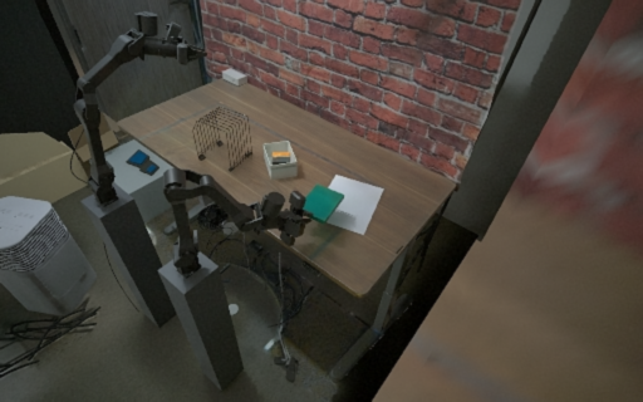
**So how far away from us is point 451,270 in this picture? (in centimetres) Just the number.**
235

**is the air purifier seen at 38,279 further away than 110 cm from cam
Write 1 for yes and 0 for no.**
1

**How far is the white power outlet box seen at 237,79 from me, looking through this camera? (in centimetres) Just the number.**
211

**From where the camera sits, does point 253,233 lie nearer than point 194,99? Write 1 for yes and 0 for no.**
0

